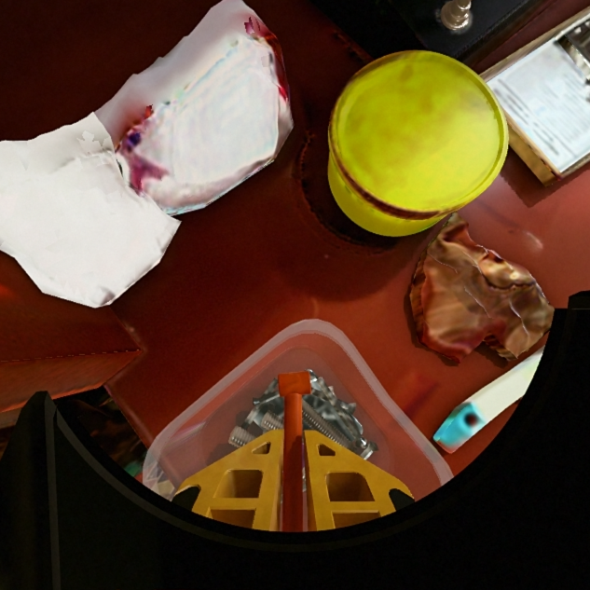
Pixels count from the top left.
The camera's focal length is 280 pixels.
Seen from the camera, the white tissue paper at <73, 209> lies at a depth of 14.2 cm.
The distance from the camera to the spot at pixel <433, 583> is 1.3 cm.
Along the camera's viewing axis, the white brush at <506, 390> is 15.5 cm out.
